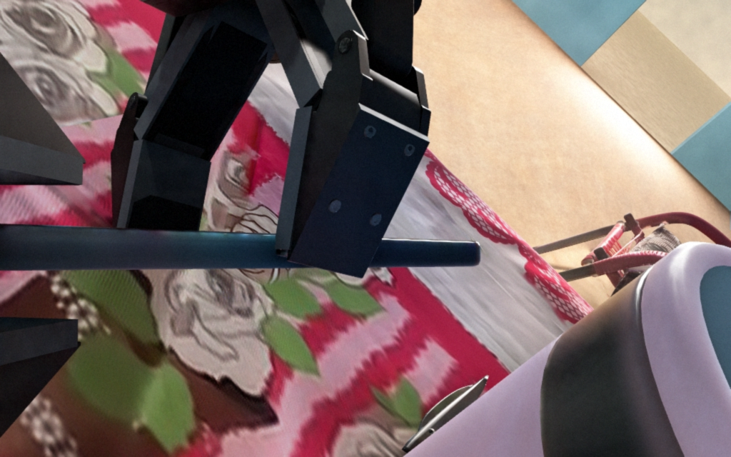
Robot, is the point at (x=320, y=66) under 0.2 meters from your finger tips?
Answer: yep
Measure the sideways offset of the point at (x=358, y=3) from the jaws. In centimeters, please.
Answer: Approximately 7.3 centimeters to the right.
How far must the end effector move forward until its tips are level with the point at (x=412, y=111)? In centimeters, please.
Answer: 2.7 centimeters or so.
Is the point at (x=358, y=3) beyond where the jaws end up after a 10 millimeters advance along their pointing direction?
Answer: yep
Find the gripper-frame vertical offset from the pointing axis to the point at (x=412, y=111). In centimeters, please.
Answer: You'd move 3.5 centimeters up.
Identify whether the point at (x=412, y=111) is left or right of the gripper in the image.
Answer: Right.
